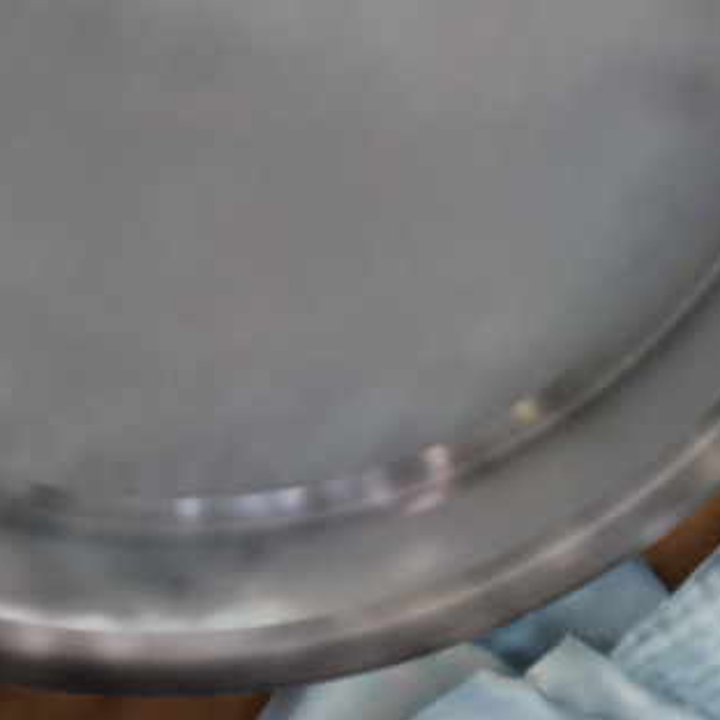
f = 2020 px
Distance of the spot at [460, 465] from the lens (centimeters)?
Roughly 8.7 centimeters from the viewpoint.
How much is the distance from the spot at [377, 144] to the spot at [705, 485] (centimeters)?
2.0 centimeters
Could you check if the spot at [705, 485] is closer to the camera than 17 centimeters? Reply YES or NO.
YES
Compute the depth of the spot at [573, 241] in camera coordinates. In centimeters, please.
That's 8.4 centimeters.
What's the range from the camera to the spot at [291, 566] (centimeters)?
Maybe 8.6 centimeters.
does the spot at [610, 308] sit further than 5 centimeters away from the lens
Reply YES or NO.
YES
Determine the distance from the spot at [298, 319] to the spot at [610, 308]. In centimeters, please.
~1.3 centimeters
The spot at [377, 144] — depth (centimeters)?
Somewhere near 8.4 centimeters.
